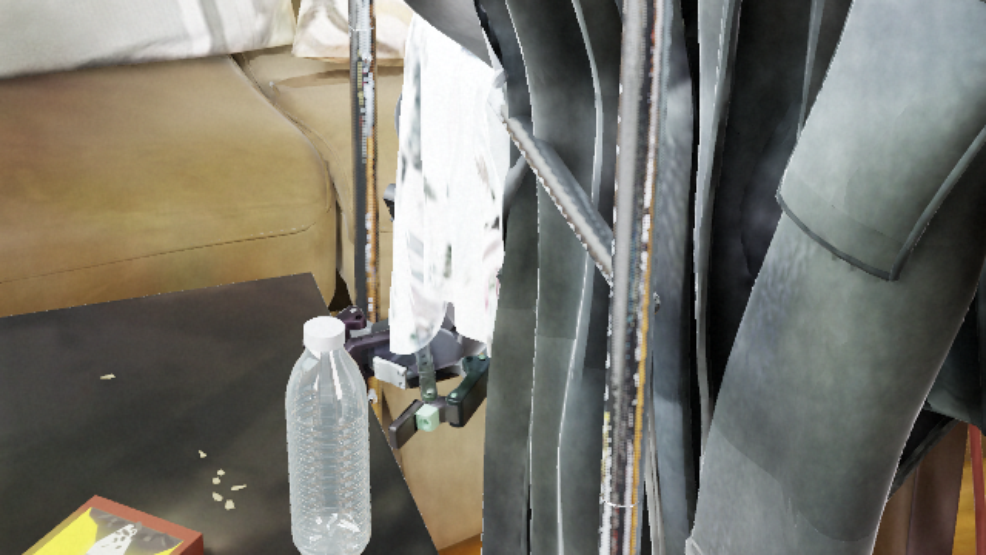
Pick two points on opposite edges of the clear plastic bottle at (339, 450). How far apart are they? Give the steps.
Actual size ≈ 5.9 cm
Endpoints: (288, 452), (368, 449)
Apparent size = sqrt((368 - 288)^2 + (452 - 449)^2) = 80 px
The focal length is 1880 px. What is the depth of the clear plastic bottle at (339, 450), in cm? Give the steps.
Depth = focal length * actual size / apparent size = 1880 * 5.9 / 80 = 138.7 cm
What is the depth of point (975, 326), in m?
1.012
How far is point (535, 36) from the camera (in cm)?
106.0
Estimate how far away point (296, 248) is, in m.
1.919
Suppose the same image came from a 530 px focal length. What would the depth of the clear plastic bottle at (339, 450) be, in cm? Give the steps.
Depth = focal length * actual size / apparent size = 530 * 5.9 / 80 = 39.1 cm
